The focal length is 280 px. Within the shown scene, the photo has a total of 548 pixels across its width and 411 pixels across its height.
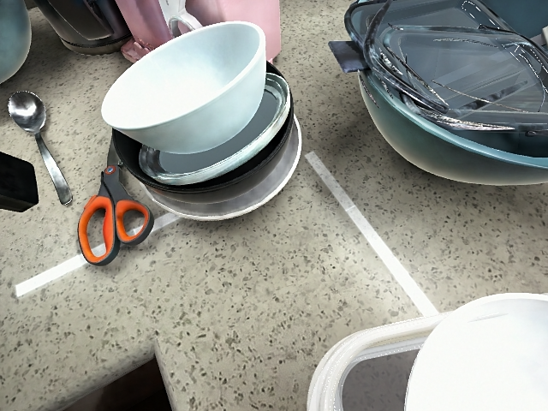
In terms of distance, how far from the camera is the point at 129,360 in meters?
0.25

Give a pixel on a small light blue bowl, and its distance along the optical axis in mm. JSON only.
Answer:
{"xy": [163, 108], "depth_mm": 292}

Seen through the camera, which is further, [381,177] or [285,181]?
[381,177]

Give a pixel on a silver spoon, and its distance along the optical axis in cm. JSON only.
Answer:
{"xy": [24, 104], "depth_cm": 37.4}

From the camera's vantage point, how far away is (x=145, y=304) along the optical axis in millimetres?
263

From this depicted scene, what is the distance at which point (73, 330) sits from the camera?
257 millimetres

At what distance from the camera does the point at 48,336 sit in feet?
0.84

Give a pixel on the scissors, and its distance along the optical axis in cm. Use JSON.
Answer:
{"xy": [109, 200], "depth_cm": 29.7}

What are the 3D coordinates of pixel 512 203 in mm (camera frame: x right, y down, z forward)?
(237, -2, 283)

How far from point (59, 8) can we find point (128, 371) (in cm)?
37.9

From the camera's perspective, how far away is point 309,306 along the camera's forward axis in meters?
0.25

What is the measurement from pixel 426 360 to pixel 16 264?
36.7 cm

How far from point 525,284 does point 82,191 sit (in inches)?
17.75

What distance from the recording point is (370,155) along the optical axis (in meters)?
0.32

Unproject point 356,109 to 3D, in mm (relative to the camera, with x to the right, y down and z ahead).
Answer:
(101, -118, 347)

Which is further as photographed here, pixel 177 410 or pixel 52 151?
pixel 52 151

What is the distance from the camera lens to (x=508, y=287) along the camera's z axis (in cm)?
25.0

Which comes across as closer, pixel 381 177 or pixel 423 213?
pixel 423 213

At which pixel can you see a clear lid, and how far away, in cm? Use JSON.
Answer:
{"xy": [481, 64], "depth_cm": 24.5}

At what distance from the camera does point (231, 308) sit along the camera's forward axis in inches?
10.10

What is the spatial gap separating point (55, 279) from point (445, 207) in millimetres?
393
